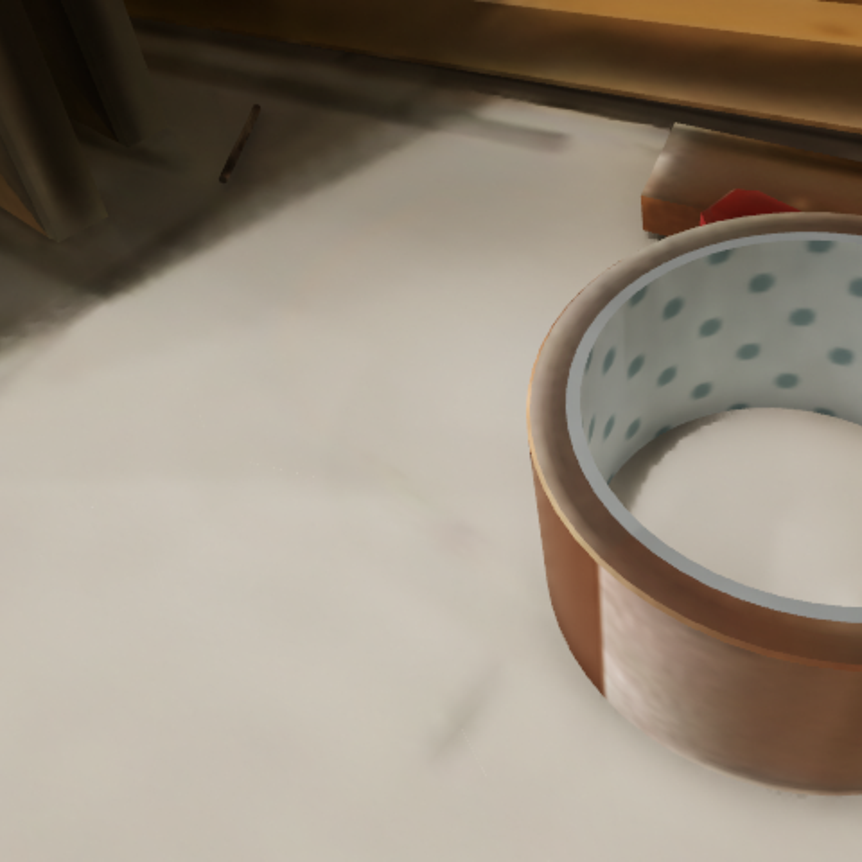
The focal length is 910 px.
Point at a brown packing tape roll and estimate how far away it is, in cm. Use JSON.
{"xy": [767, 302], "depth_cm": 19.4}
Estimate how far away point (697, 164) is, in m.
0.259
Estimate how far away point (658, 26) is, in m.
0.279
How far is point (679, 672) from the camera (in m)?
0.145
